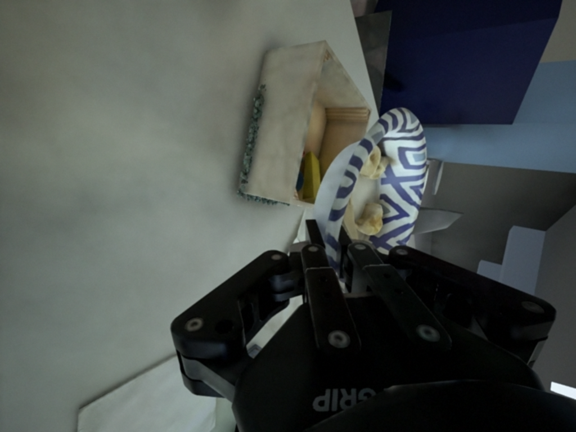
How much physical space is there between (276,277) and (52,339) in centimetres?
14.3

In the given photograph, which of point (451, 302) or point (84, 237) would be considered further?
point (84, 237)

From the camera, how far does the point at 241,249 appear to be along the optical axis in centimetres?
26.7

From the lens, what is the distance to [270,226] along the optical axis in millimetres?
299

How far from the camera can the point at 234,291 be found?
9.8 centimetres

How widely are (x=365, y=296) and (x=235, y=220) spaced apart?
17.5cm

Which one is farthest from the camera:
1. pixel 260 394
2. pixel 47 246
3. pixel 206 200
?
pixel 206 200

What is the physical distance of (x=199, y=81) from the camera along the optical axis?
0.622 feet

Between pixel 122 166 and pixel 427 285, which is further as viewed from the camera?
pixel 122 166

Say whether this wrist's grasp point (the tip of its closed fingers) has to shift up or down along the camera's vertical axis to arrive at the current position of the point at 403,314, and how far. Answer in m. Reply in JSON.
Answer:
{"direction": "down", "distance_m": 0.019}

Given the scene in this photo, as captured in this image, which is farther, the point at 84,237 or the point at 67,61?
the point at 84,237

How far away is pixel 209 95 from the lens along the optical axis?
19.8 cm

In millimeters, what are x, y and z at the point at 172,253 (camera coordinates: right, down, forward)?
(-91, 30, 202)

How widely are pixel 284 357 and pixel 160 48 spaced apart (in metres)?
0.190

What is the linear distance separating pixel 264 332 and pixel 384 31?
0.647 metres

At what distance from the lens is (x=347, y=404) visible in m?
0.061

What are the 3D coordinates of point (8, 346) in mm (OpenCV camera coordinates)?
(-147, 69, 135)

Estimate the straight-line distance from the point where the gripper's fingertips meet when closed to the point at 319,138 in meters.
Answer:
0.198

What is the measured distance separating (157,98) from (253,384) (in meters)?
0.175

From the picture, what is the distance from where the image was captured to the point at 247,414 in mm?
61

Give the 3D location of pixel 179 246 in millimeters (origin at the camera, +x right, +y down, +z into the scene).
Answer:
(-87, 25, 206)

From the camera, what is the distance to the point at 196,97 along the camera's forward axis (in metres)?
0.190

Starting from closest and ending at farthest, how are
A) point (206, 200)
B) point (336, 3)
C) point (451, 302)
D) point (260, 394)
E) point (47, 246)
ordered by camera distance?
point (260, 394) < point (451, 302) < point (47, 246) < point (206, 200) < point (336, 3)

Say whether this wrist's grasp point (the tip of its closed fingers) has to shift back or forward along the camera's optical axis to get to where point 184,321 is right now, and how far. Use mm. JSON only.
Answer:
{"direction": "back", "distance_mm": 89}

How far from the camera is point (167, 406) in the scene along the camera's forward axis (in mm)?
227

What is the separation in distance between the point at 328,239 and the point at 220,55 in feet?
0.551

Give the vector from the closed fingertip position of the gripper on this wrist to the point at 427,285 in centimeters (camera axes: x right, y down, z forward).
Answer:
(4.3, 2.0, -5.4)
